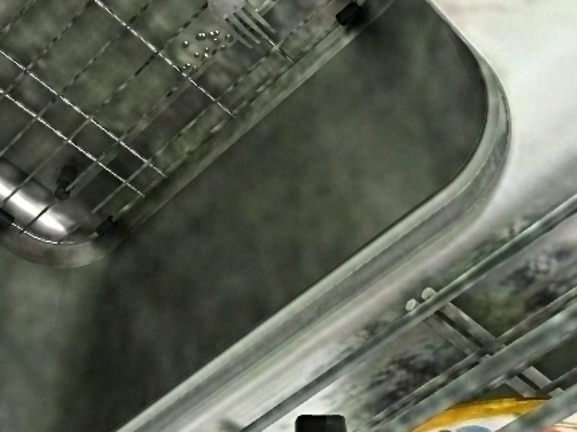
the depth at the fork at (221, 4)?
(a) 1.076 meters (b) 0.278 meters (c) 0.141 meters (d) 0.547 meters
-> d
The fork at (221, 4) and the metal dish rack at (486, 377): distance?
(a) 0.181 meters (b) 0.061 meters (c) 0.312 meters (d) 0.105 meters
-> c
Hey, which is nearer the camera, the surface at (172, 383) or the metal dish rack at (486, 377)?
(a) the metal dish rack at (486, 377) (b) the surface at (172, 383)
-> a
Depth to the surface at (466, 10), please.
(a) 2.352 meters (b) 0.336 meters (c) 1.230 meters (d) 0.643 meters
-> b
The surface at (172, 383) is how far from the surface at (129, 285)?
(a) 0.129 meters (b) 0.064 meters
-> a
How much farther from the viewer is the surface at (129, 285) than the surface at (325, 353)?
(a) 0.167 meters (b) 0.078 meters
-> a
